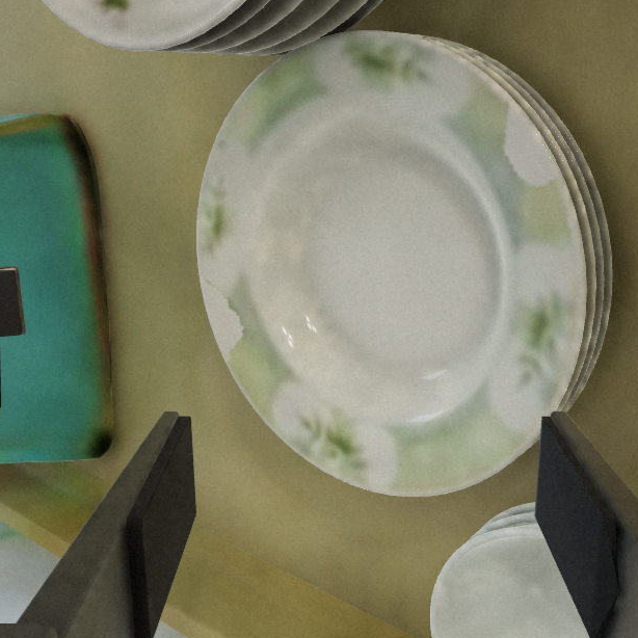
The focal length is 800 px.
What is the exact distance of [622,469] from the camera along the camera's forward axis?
357 millimetres

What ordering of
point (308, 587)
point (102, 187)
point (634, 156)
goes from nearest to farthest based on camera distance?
point (634, 156), point (308, 587), point (102, 187)

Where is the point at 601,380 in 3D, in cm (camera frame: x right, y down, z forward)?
(12.7, 2.8, 35.4)

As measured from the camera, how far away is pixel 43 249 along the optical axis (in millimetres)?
532

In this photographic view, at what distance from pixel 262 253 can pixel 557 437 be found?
0.233 metres

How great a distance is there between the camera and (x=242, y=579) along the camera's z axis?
54.1 cm

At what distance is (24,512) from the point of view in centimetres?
62.8

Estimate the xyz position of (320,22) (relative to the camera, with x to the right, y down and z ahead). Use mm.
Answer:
(1, -122, 328)

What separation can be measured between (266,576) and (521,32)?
37.0 centimetres

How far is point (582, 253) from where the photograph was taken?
0.282 metres

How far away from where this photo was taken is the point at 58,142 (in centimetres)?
53.2

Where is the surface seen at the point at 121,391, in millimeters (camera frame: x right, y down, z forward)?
(-144, 53, 586)

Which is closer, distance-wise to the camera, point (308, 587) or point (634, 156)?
point (634, 156)

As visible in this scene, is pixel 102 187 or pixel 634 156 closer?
pixel 634 156

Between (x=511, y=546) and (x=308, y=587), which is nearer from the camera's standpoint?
(x=511, y=546)

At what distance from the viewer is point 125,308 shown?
560 millimetres

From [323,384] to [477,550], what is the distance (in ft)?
0.362

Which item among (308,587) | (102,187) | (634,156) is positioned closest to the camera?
(634,156)

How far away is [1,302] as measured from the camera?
342 mm

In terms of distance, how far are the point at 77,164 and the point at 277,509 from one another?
0.265m

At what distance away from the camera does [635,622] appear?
0.463 ft

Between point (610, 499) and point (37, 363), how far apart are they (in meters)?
0.465

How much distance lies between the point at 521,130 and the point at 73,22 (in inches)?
7.29
